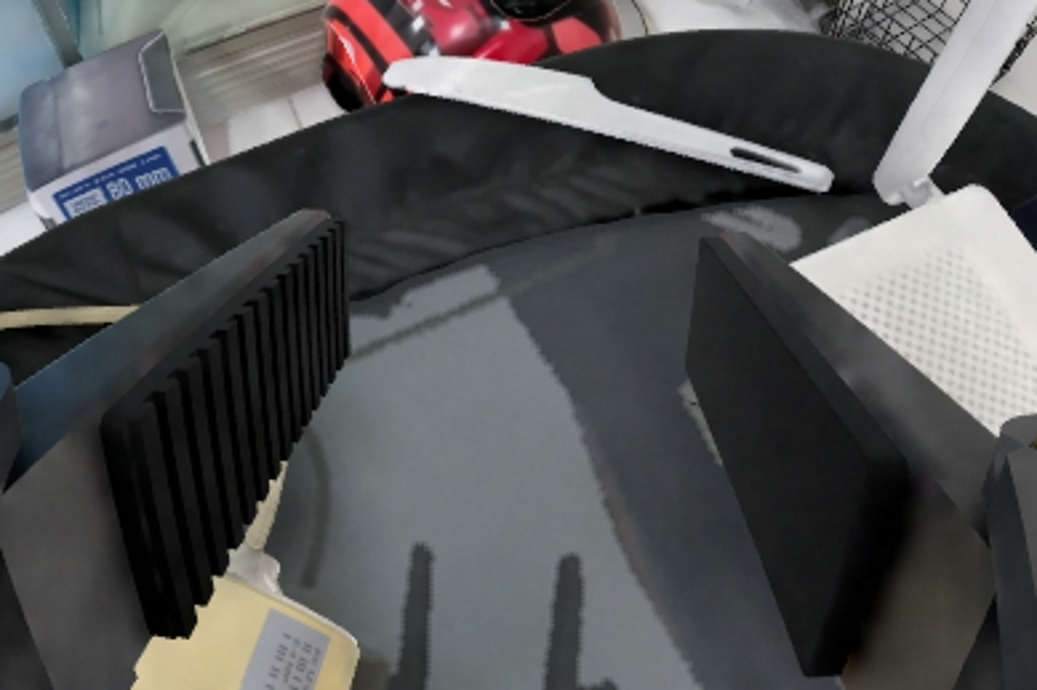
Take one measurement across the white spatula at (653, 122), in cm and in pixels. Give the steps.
Real size ≈ 14.6 cm
Endpoints: (399, 60), (818, 163)
Size in pixels = √((818 − 399)² + (163 − 60)²) = 431 px
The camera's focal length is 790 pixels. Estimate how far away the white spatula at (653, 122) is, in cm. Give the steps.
Distance = focal length × real size ÷ size in pixels = 790 × 14.6 ÷ 431 = 26.8 cm
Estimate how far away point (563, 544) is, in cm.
19.1
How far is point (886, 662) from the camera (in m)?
0.047
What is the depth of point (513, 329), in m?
0.220
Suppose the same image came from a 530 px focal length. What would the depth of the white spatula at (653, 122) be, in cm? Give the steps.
Distance = focal length × real size ÷ size in pixels = 530 × 14.6 ÷ 431 = 18.0 cm
